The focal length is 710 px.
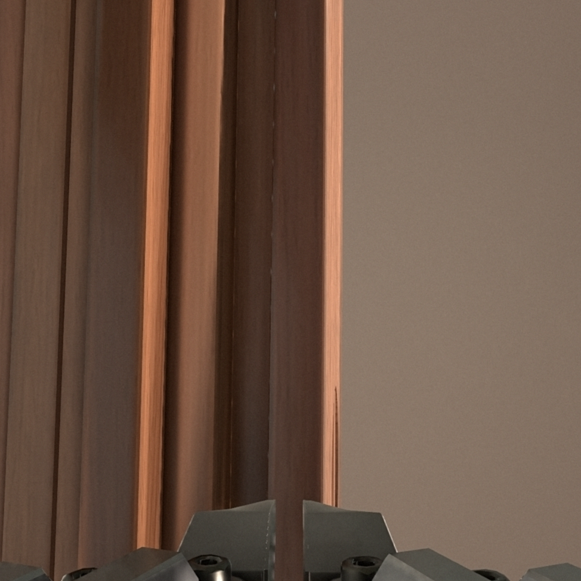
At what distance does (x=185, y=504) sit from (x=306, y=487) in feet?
0.113

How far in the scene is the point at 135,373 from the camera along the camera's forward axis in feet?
0.572

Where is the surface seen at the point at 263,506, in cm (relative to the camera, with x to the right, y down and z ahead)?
(-0.5, 3.8, 12.6)

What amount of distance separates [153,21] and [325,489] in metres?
0.133

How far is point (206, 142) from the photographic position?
20.0 cm

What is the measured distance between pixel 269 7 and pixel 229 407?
0.126 metres

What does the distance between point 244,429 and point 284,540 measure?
1.60 inches

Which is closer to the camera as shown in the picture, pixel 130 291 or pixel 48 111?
pixel 130 291

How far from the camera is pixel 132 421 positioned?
0.568 ft

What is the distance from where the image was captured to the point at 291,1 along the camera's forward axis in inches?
7.79

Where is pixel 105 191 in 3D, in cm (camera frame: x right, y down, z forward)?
(-4.7, -2.5, 17.9)

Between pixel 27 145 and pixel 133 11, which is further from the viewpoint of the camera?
pixel 27 145

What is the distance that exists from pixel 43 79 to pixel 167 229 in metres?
0.058

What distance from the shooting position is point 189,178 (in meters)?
0.199

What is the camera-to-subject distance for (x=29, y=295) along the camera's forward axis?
19.9cm

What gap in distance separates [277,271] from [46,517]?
0.092 meters

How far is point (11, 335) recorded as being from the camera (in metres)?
0.202

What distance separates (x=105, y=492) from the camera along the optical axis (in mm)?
172

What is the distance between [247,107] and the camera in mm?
221

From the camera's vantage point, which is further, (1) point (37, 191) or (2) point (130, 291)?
(1) point (37, 191)

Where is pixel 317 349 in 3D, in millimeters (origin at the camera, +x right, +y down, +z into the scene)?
(7, 15, 185)
